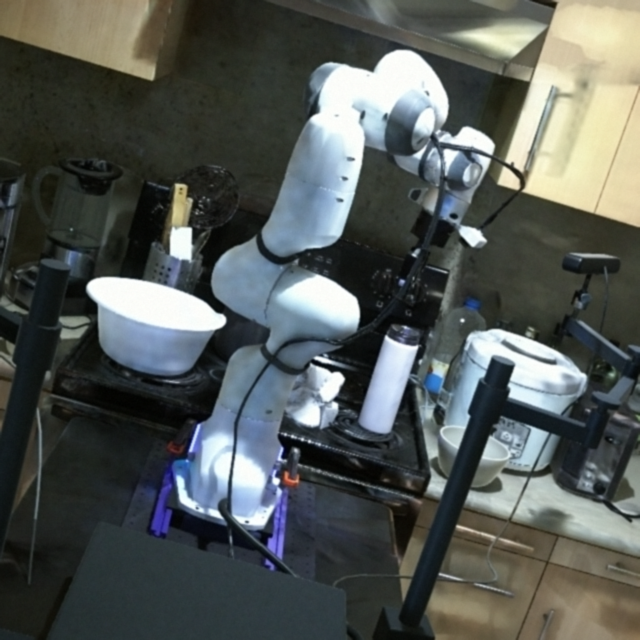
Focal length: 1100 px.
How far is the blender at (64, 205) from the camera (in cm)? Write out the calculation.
Actual size ≈ 17.4 cm
Edges: (32, 199), (107, 215)
Apparent size = sqrt((107 - 32)^2 + (215 - 199)^2) = 77 px
Depth = focal length * actual size / apparent size = 1100 * 17.4 / 77 = 248.6 cm
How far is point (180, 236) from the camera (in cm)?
239.1
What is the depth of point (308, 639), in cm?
138.8
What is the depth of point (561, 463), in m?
2.451
